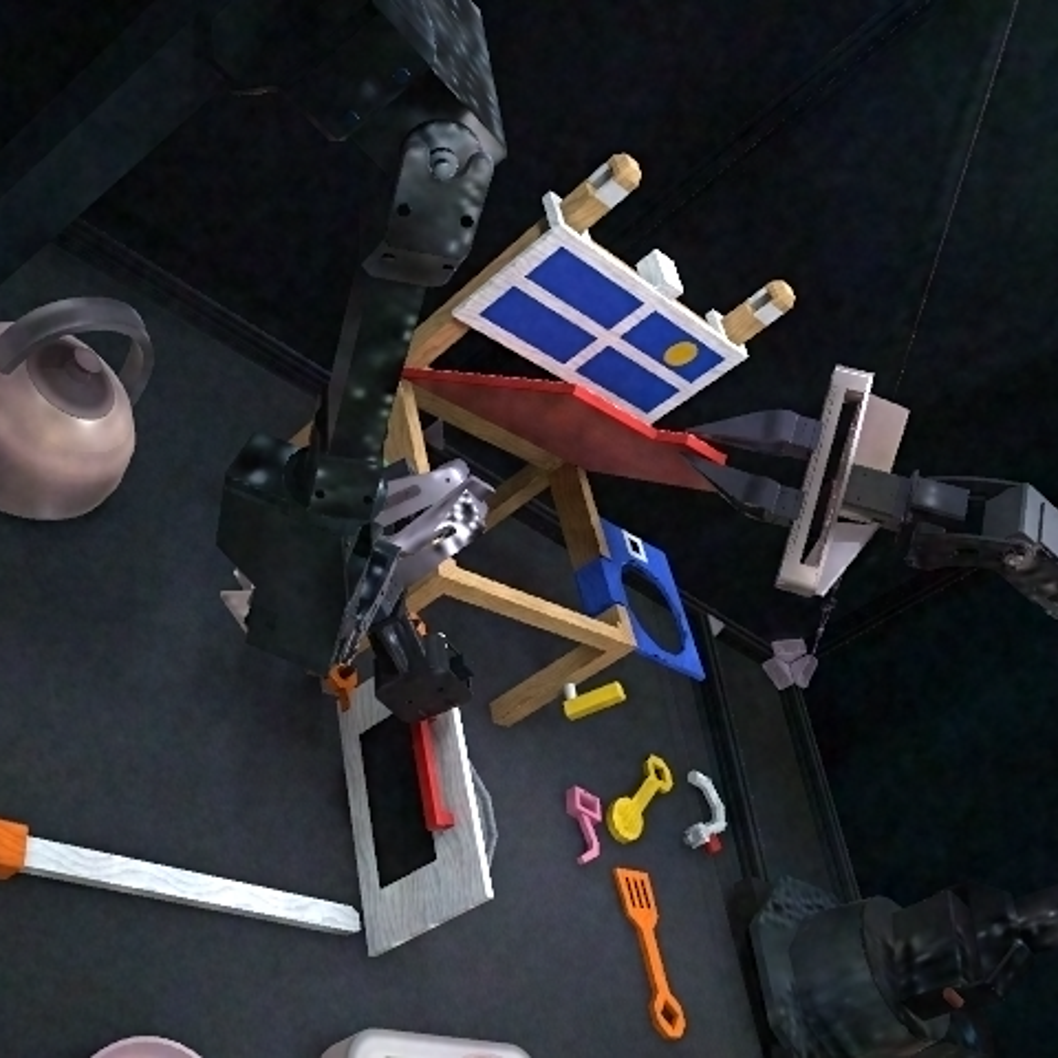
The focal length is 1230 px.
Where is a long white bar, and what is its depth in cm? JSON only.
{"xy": [27, 854], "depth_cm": 62.4}
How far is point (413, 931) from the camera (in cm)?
73.4
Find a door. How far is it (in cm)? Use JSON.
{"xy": [424, 818], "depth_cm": 75.5}
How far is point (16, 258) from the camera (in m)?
0.41
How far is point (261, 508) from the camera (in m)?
0.53
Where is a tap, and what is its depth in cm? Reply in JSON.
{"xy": [704, 838], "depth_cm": 110.8}
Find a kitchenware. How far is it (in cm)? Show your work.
Location: (80, 386)
Endpoints: (49, 403), (96, 356)
Apparent size = √((96 − 49)² + (403 − 356)²) = 66 px
Actual size ≈ 4.0 cm
Depth = focal length × actual size ÷ apparent size = 1230 × 4.0 ÷ 66 = 74.5 cm
